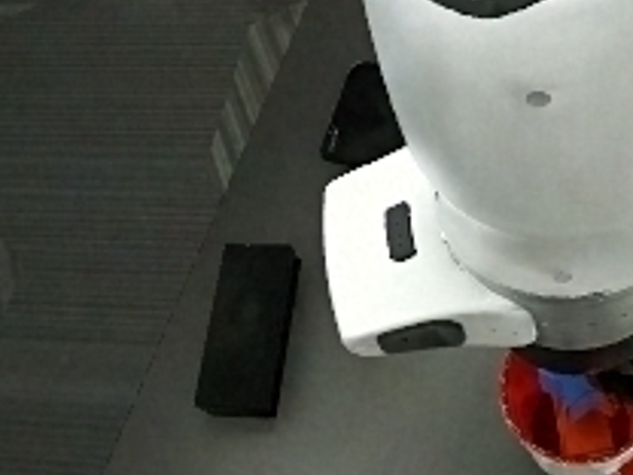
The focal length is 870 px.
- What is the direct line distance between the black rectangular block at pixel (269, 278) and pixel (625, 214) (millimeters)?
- 463 millimeters
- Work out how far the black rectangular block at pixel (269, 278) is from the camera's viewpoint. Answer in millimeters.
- 651 millimeters
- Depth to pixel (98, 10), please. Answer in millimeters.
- 2105 millimeters
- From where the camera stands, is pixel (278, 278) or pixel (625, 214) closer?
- Pixel (625, 214)
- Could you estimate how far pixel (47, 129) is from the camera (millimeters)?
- 1985 millimeters
